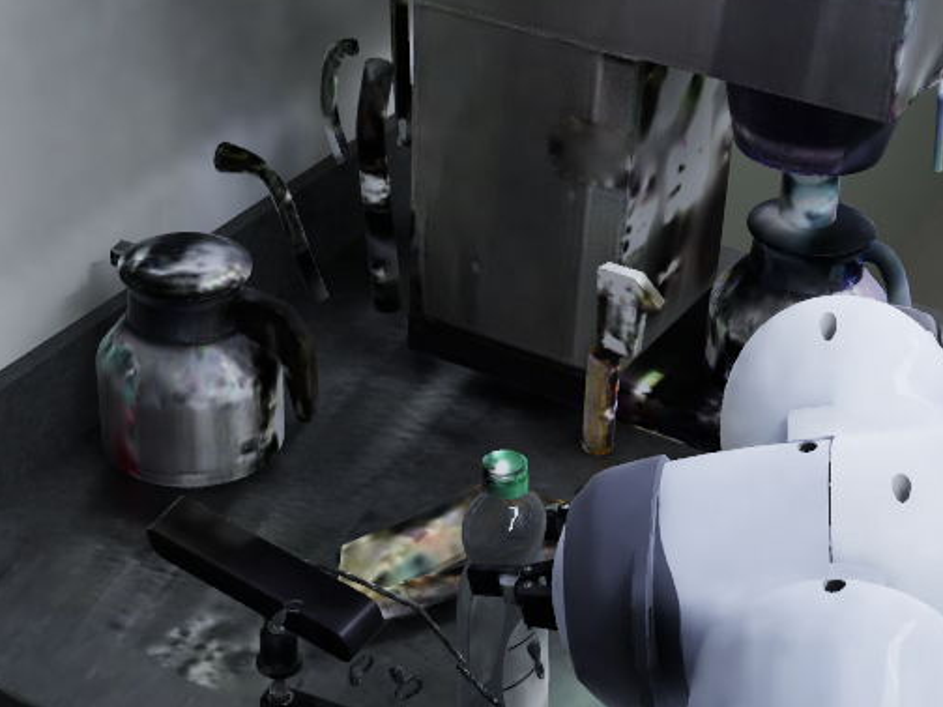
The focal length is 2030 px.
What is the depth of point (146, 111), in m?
1.785
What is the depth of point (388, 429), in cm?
183.6
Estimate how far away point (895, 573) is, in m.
0.724
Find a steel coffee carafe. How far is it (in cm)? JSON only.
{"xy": [204, 419], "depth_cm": 171.5}
